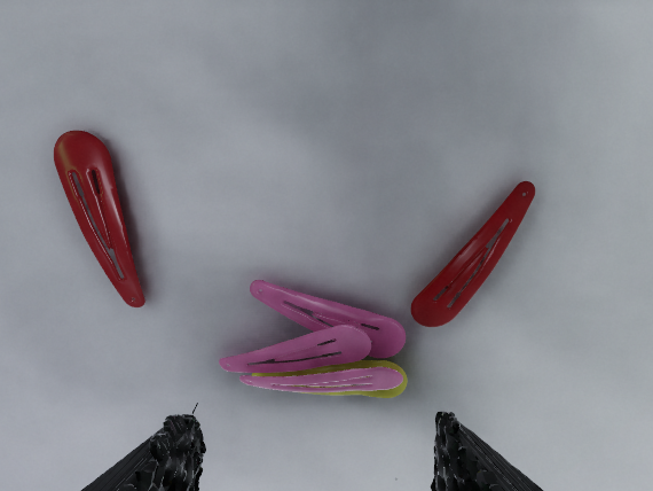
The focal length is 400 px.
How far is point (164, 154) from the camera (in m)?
0.093
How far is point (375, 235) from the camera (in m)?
0.102
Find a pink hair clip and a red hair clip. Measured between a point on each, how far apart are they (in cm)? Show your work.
Pink hair clip: pixel (289, 383), depth ≈ 10.7 cm
Red hair clip: pixel (438, 318), depth ≈ 10.8 cm
Difference across the image ≈ 4.4 cm
Depth difference = 10.8 - 10.7 = 0.1 cm
Straight-line distance = √(difference across the image² + depth difference²) = √(4.4² + 0.1²) = 4.4 cm
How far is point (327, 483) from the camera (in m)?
0.140
